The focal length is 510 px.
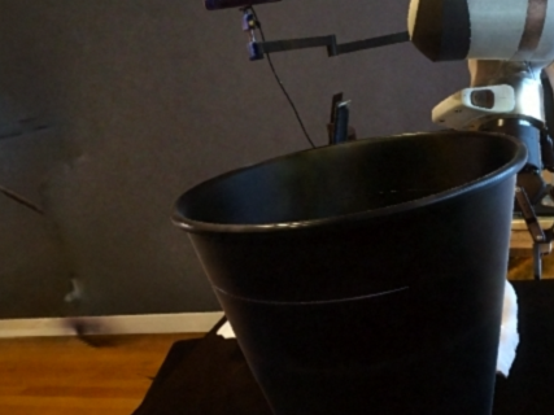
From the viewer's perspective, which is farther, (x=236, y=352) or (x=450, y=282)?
(x=236, y=352)

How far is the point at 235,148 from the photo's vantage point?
2.20 metres

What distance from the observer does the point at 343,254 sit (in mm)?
286

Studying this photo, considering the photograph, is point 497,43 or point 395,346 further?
point 497,43

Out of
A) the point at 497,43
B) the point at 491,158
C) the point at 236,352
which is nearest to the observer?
the point at 491,158

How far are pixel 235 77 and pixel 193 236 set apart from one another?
1.84m

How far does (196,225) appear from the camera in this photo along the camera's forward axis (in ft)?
1.06

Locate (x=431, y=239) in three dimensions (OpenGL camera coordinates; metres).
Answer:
(0.090, -0.018, -0.287)

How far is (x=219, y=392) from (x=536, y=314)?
0.41m

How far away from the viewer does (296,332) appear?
323mm

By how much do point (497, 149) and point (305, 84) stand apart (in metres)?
1.66

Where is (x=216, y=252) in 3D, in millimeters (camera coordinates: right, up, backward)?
(-38, -28, -332)

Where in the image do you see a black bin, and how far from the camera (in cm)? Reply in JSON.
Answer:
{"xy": [332, 235], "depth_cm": 28.1}

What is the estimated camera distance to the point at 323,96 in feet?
6.52

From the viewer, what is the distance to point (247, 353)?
0.38 meters

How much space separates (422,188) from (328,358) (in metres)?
0.24

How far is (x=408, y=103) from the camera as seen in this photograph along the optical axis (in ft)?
6.14

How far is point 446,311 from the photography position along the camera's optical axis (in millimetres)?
313
